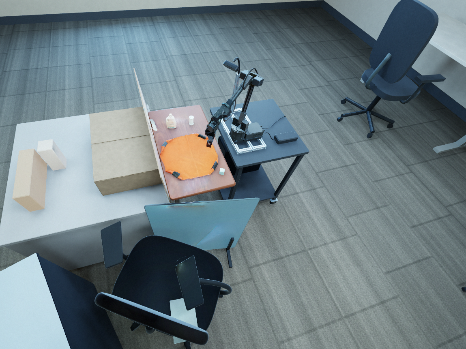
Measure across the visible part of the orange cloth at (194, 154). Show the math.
Real span: about 30.3 cm
Edge pixels: (163, 162), (215, 150)
Span in the image = sqrt((215 - 163)^2 + (162 - 150)^2) = 53 px
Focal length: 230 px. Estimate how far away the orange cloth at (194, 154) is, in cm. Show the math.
Distance from the camera = focal length * real span / span in the image = 230 * 30.3 / 53 = 131.5 cm
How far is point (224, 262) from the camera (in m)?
1.718
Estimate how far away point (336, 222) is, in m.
1.961
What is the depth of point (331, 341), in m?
1.496
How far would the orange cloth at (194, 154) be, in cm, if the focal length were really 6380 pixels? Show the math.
Distance from the camera = focal length * real span / span in the image = 6380 * 30.3 / 53 = 3647.4 cm
